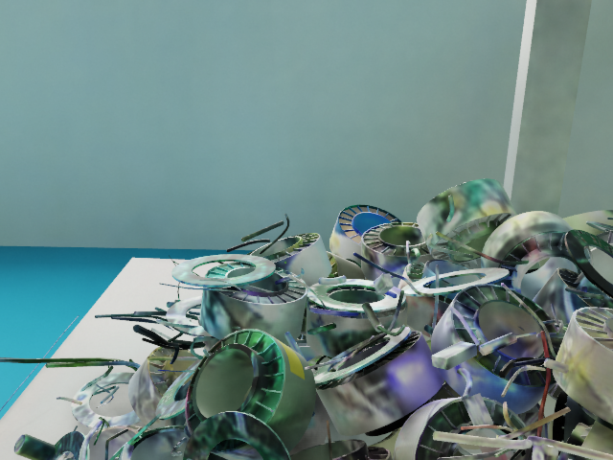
**Question:** The ring board at pixel (317, 290) — depth in centimeters?
**Answer:** roughly 44.2 centimeters

**Question:** Which one is less deep in the scene, the surface at (382, 439) or the surface at (533, 7)?
**Answer:** the surface at (382, 439)

**Question:** Need the farther of the surface at (521, 346) and the surface at (125, 322) from the camera.
**Answer:** the surface at (125, 322)

**Question:** How far into the scene is the surface at (583, 350), counting from the camera in centimeters?
**Answer:** roughly 28.0 centimeters

**Question:** Which one is more distant from the lens: the surface at (395, 248) or the surface at (563, 231)?
**Answer:** the surface at (395, 248)

